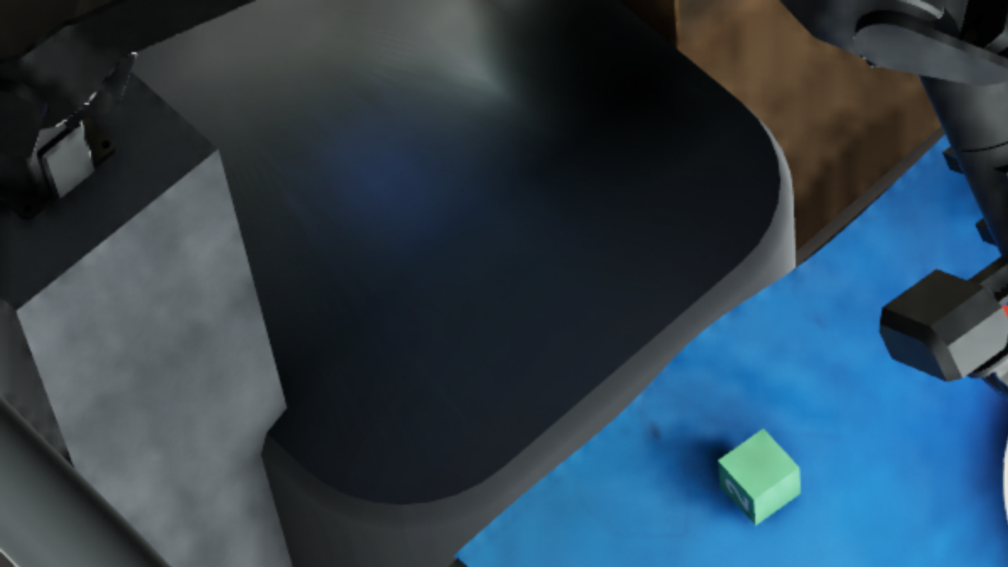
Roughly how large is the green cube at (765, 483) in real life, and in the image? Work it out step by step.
Real size: about 3.8 cm
Edges: (734, 449), (784, 504)
Size in the image = sqrt((784 - 734)^2 + (504 - 449)^2) = 74 px
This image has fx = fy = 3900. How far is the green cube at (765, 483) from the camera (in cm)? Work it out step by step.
Distance from the camera = focal length * real size / size in the image = 3900 * 3.8 / 74 = 200.3 cm
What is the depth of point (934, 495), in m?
1.945
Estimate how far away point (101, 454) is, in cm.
219.0
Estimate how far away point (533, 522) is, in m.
1.949
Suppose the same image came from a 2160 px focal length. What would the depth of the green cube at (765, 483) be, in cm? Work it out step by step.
Distance from the camera = focal length * real size / size in the image = 2160 * 3.8 / 74 = 110.9 cm
